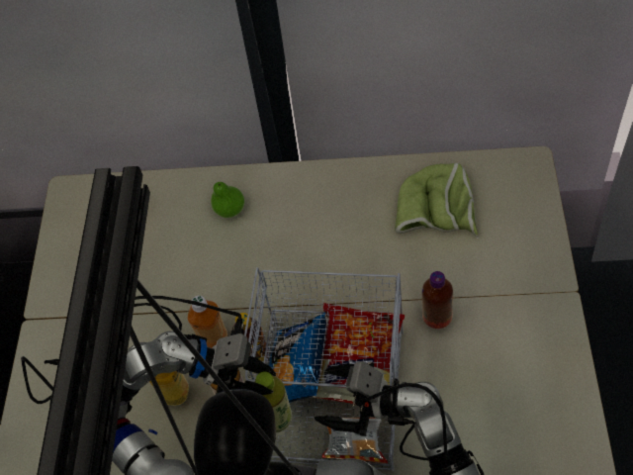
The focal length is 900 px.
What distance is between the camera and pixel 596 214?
2.66 m

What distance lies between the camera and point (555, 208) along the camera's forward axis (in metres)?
1.99

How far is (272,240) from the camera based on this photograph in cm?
201.6

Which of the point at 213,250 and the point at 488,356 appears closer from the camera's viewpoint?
the point at 488,356

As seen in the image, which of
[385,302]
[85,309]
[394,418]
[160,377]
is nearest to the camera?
[85,309]

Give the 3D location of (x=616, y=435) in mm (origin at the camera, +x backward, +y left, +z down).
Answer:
(-2444, -819, 541)

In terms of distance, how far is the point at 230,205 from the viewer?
2023 millimetres

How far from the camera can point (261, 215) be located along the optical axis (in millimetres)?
2061

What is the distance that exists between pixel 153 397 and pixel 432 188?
0.76m

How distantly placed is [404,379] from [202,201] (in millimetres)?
656

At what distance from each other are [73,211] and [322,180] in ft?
1.96

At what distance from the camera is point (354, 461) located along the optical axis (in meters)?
1.38

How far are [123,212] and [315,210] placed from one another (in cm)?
131.7

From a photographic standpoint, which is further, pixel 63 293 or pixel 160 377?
pixel 63 293

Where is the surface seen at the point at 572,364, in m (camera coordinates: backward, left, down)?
(-1.768, -0.505, 0.251)

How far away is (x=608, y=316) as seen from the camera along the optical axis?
2653 millimetres

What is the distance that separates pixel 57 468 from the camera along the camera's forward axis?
2.048 feet
